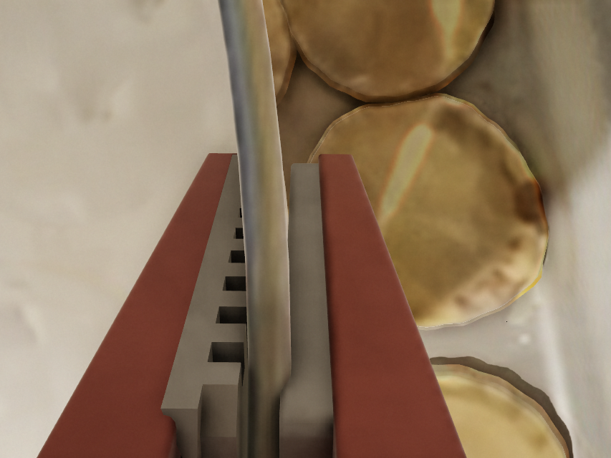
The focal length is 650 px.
[request] Give an estimate of the distance between the spot at pixel <72, 255> and the spot at pixel <112, 17>.
(A) 3.6 cm (B) 6.0 cm (C) 9.9 cm
[reply] A
[request] Along the optical axis, what's the offset from the spot at pixel <190, 152> to the spot at pixel <565, 366>?
(A) 11.2 cm (B) 23.8 cm (C) 5.3 cm (D) 50.6 cm
[reply] C
[request] How far from the camera would you say the spot at pixel <584, 166> is?
(A) 6.1 cm (B) 1.3 cm (C) 13.3 cm (D) 2.8 cm
[reply] C
[request] Using depth, how far is the spot at pixel <409, 35> from the spot at pixel <584, 166>?
(A) 4.7 cm (B) 23.7 cm (C) 13.8 cm (D) 8.1 cm
[reply] A
[request] From where this photo was taken, how far away is the spot at pixel <112, 17>?
(A) 38.6 cm (B) 4.8 cm (C) 19.2 cm (D) 9.6 cm
[reply] D
